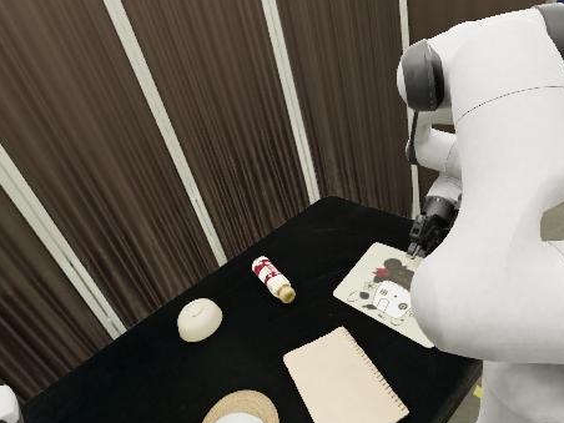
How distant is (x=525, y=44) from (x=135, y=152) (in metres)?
1.289

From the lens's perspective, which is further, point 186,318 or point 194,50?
point 194,50

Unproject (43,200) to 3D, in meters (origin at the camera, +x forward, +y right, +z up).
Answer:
(1.114, -0.820, 0.040)

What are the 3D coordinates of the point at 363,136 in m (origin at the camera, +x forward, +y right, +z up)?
(1.495, 0.370, 0.344)

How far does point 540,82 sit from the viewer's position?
0.310 m

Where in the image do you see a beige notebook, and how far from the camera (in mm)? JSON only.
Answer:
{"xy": [315, 368], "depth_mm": 687}

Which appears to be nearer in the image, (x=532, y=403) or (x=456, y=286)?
(x=456, y=286)

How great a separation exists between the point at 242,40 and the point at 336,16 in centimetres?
37.4

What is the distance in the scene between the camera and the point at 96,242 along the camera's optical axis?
1.267 metres

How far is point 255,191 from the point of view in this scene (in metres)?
1.518

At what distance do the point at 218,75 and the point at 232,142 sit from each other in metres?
0.277

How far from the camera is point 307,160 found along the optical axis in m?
1.420

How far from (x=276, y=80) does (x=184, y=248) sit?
86.8 centimetres

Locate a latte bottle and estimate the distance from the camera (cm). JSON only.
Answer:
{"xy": [263, 265], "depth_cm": 93.9}

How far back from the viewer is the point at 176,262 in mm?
1543

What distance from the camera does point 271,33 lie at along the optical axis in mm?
1167

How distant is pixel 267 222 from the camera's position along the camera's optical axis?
63.26 inches

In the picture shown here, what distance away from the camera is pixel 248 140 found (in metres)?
1.392

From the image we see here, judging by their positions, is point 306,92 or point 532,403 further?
point 306,92
